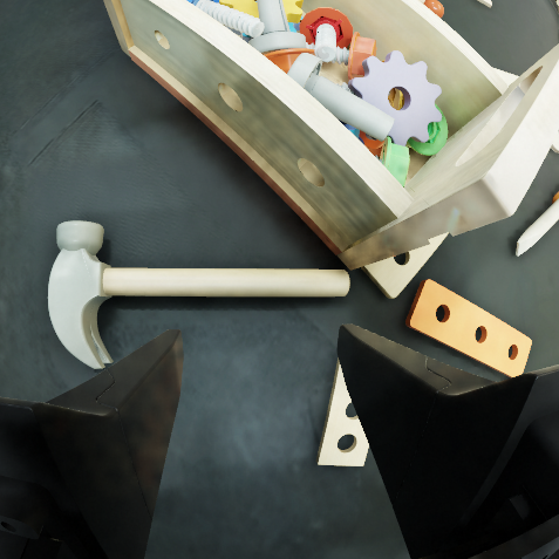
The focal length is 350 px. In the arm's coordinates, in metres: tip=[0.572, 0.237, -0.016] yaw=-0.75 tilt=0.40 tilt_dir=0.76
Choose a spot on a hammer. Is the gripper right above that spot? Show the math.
Hammer: at (91, 285)
Spot straight below the gripper: (245, 327)
Offset right in the picture ≈ -0.076 m
Offset up in the picture ≈ 0.022 m
Picture right, in the arm's axes = (cos(yaw), sin(yaw)) = (cos(-0.75), sin(-0.75)) = (0.732, -0.682)
Picture up, in the arm's axes = (-sin(yaw), cos(yaw)) = (0.682, 0.732)
Move = offset right × picture right + offset up × picture up = -0.076 × (0.732, -0.682) + 0.022 × (0.682, 0.732) = (-0.041, 0.068) m
Target = tip + move = (0.572, 0.237) + (-0.041, 0.068) = (0.531, 0.305) m
Distance to move = √((-0.041)² + 0.068²) = 0.079 m
Lined up (within 0.02 m)? 0.079 ≥ 0.02, so no
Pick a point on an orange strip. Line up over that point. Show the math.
Orange strip: at (430, 292)
Spot straight below the gripper: (245, 327)
Offset right in the picture ≈ 0.110 m
Offset up in the picture ≈ 0.015 m
Picture right, in the arm's axes = (cos(yaw), sin(yaw)) = (cos(-0.75), sin(-0.75)) = (0.732, -0.682)
Picture up, in the arm's axes = (-sin(yaw), cos(yaw)) = (0.682, 0.732)
Move = offset right × picture right + offset up × picture up = 0.110 × (0.732, -0.682) + 0.015 × (0.682, 0.732) = (0.091, -0.064) m
Target = tip + move = (0.572, 0.237) + (0.091, -0.064) = (0.663, 0.173) m
Distance to move = √(0.091² + (-0.064)²) = 0.111 m
Lined up before moving (within 0.02 m)? 0.111 ≥ 0.02, so no
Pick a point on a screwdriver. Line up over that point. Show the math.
Screwdriver: at (547, 219)
Spot straight below the gripper: (245, 327)
Offset right in the picture ≈ 0.224 m
Offset up in the picture ≈ 0.064 m
Picture right, in the arm's axes = (cos(yaw), sin(yaw)) = (cos(-0.75), sin(-0.75)) = (0.732, -0.682)
Picture up, in the arm's axes = (-sin(yaw), cos(yaw)) = (0.682, 0.732)
Move = offset right × picture right + offset up × picture up = 0.224 × (0.732, -0.682) + 0.064 × (0.682, 0.732) = (0.208, -0.106) m
Target = tip + move = (0.572, 0.237) + (0.208, -0.106) = (0.780, 0.131) m
Distance to move = √(0.208² + (-0.106)²) = 0.233 m
Lined up before moving (within 0.02 m)? 0.233 ≥ 0.02, so no
